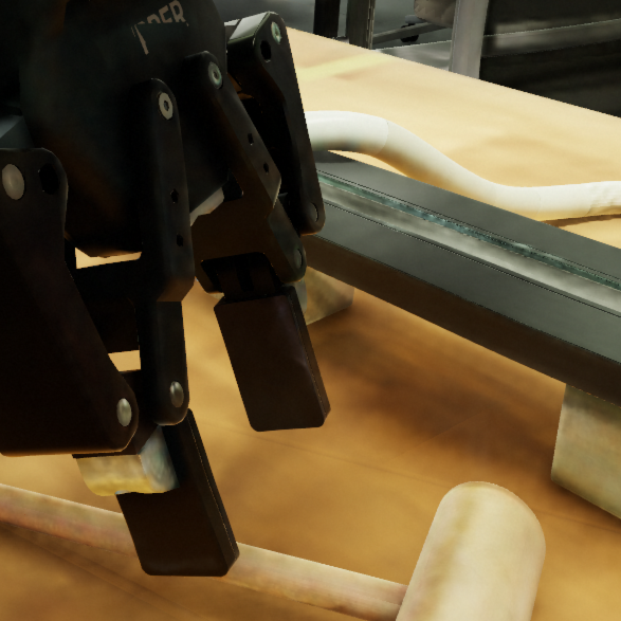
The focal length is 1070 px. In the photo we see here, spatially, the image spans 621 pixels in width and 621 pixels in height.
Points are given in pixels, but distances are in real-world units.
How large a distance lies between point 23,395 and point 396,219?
223mm

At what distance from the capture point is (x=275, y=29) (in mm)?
277

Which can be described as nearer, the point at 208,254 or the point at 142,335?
the point at 142,335

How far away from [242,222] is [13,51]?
0.271ft

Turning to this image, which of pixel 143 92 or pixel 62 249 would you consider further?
pixel 143 92

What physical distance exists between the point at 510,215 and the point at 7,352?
23.9 cm

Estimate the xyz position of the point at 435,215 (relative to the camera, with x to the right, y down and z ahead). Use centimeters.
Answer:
(4.3, -3.3, 37.9)

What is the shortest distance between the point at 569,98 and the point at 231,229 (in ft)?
3.995

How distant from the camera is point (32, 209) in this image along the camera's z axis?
0.574 feet

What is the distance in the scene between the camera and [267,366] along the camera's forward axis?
0.280 m

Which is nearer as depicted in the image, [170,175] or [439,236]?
[170,175]

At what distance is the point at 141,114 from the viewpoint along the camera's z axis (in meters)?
0.208

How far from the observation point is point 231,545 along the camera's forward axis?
0.229 meters

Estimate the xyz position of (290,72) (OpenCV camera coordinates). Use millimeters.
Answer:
(-5, -62, 282)

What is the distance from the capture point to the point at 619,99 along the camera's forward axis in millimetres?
1442

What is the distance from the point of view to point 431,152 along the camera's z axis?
44.2 centimetres

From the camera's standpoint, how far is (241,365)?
282 millimetres
